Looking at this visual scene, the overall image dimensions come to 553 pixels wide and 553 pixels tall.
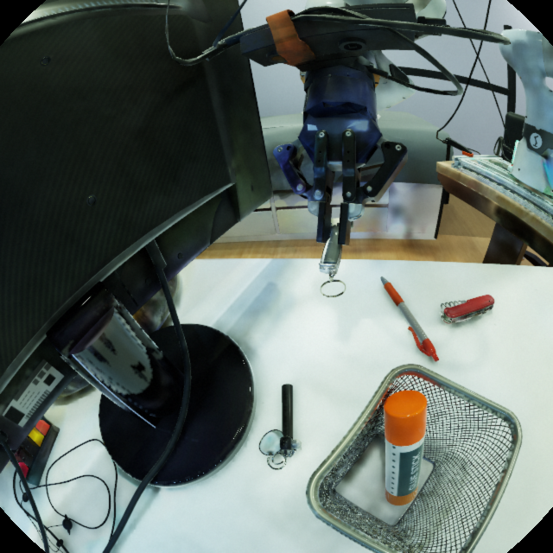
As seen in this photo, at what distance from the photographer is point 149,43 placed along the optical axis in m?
0.11

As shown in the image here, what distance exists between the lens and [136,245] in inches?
6.56

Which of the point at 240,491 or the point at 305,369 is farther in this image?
the point at 305,369

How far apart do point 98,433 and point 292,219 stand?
1.63 metres

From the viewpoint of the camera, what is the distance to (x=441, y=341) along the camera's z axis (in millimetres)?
237

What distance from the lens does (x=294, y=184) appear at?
8.80 inches

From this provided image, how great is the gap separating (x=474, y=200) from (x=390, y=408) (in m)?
0.67

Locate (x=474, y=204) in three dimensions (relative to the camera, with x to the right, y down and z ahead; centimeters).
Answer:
(54.1, -19.7, 50.5)

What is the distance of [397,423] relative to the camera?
0.11 meters

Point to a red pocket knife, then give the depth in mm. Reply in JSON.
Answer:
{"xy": [477, 306], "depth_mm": 240}

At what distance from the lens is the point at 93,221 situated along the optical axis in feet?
0.41

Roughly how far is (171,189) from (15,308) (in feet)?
0.47

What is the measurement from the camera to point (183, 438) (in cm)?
18.7

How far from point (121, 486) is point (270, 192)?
0.41 m

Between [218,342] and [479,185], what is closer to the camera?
[218,342]

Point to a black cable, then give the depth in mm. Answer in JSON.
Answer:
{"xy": [149, 478], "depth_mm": 150}

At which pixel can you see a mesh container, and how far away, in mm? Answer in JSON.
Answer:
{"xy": [366, 502], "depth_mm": 134}

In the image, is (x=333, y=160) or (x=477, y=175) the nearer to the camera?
(x=333, y=160)

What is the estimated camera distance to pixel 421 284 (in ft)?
1.01

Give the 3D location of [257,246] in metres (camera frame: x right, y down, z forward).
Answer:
(-0.137, -0.219, 1.810)
